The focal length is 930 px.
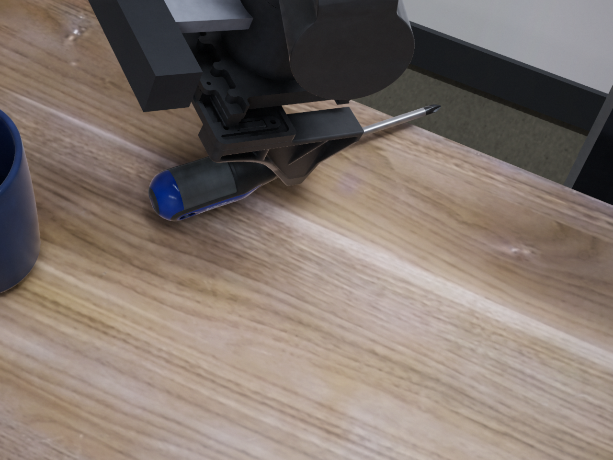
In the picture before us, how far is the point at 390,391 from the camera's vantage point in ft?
1.81

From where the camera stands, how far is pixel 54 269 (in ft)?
1.92

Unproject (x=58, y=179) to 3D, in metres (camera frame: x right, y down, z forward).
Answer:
(-0.166, -0.034, 0.621)

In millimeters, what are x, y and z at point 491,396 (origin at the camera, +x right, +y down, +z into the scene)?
(110, 99, 554)

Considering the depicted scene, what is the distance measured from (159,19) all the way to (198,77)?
3.8 cm

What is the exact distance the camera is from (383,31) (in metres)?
0.41

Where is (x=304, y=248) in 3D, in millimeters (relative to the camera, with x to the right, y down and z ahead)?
(-1, 12, 602)

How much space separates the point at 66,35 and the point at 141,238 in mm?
189

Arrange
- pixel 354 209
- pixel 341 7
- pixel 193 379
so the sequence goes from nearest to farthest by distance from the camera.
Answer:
pixel 341 7, pixel 193 379, pixel 354 209

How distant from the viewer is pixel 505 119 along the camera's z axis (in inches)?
71.81

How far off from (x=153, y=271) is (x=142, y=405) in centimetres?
8.9

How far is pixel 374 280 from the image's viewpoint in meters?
0.59

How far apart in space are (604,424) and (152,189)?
12.18 inches

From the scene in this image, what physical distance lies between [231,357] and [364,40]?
22.9cm

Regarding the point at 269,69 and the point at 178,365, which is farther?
the point at 178,365

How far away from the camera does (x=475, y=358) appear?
56.7 cm

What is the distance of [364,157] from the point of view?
64.4 cm

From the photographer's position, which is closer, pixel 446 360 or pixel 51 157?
pixel 446 360

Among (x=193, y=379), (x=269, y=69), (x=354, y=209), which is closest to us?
(x=269, y=69)

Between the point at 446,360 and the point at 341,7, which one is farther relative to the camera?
the point at 446,360

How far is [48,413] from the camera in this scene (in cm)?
53.5

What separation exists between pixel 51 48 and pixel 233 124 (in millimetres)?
245

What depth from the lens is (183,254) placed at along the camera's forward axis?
59.5 cm
